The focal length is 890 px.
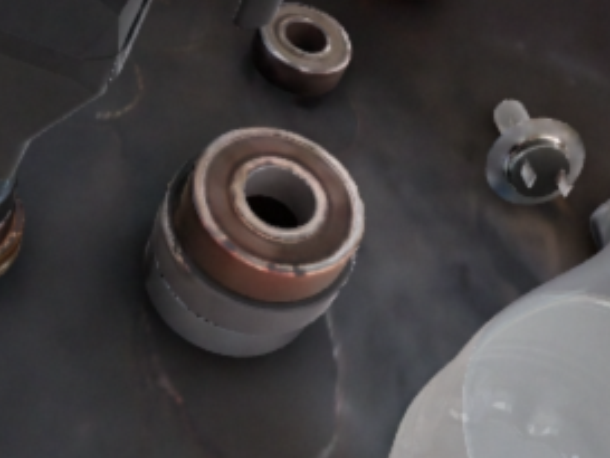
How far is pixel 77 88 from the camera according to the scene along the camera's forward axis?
135 mm

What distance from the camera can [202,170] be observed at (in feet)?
0.73

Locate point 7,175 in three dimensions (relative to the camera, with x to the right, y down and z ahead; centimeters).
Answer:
(-6.5, -1.2, 19.4)

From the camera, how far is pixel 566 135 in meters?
0.29

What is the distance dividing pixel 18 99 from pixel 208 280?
8.4cm

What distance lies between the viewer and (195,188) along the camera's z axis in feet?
0.71

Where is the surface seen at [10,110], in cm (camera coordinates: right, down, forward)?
(-5.1, -2.1, 15.3)

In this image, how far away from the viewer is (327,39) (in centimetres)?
30.8

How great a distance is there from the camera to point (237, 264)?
8.34 inches

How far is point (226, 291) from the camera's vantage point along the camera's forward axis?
0.723ft

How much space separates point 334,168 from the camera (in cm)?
23.7
